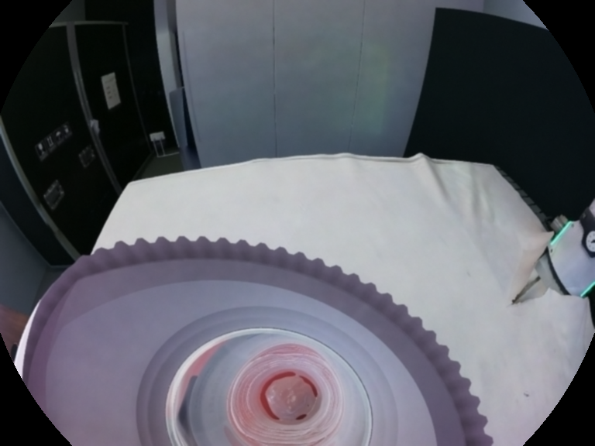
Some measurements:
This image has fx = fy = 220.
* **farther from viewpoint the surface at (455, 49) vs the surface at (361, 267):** the surface at (455, 49)
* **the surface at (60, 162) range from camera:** 27.7 inches
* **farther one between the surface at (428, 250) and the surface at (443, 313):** the surface at (428, 250)
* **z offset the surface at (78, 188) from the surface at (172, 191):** 20.2 inches
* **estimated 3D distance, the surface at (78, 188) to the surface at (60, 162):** 9.5 inches
